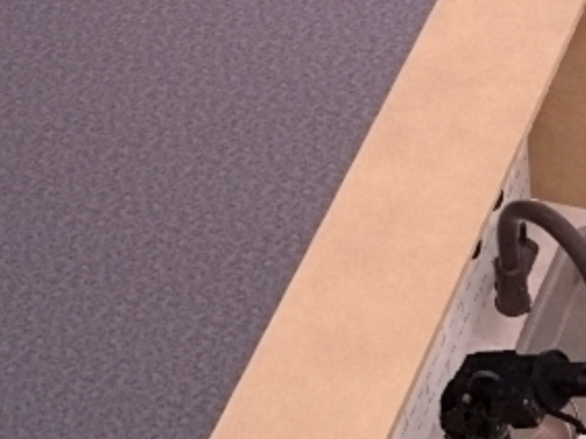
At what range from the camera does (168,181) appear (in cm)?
268.3

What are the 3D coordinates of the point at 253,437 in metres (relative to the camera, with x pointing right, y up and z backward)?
(-0.026, -0.146, -1.026)

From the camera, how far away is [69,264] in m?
2.596

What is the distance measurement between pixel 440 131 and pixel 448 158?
0.094 feet

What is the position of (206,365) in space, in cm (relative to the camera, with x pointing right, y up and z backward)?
(-13.6, -22.9, -241.2)

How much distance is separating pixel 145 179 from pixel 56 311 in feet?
1.005

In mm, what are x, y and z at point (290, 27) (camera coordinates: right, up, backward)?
(-4, 355, -2885)

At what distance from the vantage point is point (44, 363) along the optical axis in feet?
8.091

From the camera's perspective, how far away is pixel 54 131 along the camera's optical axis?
2812 millimetres

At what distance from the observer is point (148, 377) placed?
7.920 ft

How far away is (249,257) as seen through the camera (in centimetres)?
254.0

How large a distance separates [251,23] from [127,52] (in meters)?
0.240

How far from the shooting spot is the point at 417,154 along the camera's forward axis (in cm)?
116.8

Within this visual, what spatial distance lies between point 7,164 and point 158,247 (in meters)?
0.377

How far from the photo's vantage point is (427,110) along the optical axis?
1195 mm

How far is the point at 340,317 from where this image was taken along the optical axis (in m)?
1.080

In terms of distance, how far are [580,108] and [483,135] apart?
41.0 centimetres

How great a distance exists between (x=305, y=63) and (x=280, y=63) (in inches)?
1.83
